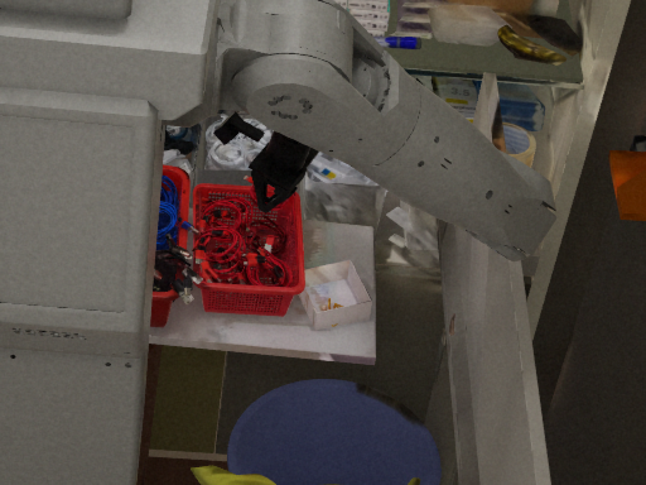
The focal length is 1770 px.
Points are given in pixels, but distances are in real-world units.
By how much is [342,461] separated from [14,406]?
1123 mm

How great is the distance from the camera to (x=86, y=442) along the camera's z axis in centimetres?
206.1

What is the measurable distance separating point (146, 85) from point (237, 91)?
0.840ft

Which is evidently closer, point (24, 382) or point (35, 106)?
point (35, 106)

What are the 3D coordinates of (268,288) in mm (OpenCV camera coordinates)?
(-78, 65, 2516)

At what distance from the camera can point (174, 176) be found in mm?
2652

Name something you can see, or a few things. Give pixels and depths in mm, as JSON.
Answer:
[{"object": "blue cable coil", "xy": [170, 210], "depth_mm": 2554}, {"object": "small white tray", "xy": [337, 277], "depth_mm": 2645}, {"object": "red cable coil", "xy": [201, 239], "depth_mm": 2557}, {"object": "gold foil packet", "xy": [526, 48], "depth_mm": 2711}]

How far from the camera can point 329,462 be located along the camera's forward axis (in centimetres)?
306.2

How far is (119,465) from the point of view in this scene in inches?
82.27

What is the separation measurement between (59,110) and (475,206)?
0.581 metres

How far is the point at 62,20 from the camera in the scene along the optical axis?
57.90 inches

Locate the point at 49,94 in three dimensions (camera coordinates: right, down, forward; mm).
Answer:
(-231, -125, 1500)

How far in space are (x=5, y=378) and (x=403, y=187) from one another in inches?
19.66

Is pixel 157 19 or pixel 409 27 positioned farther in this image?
pixel 409 27

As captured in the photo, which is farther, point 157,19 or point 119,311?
point 119,311

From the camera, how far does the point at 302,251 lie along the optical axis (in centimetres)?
257.7

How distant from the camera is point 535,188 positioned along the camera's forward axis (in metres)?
2.045

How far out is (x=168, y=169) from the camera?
2.648 meters
